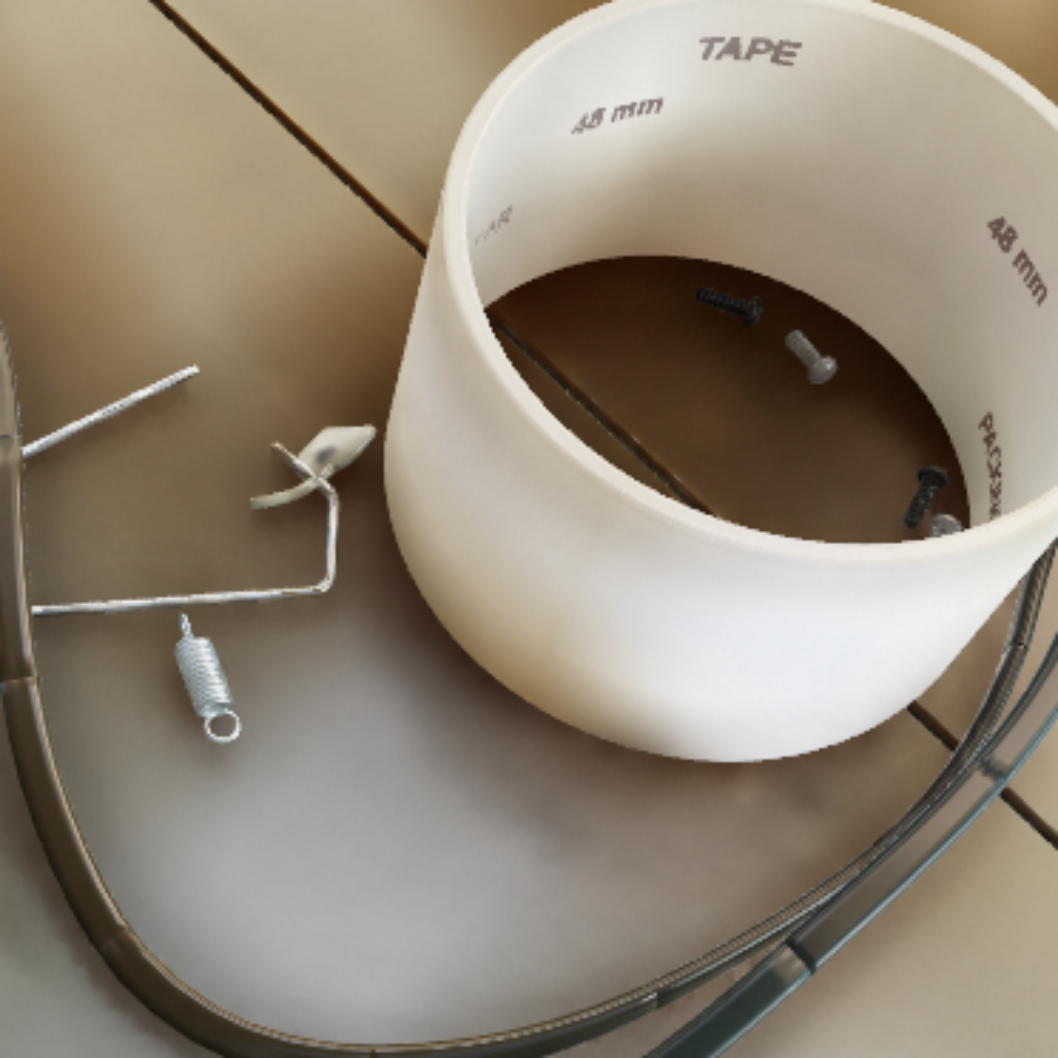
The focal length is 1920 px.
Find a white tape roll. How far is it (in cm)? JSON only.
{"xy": [490, 530], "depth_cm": 23.1}
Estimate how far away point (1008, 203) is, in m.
0.250
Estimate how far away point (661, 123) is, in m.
0.261
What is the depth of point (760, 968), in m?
0.220
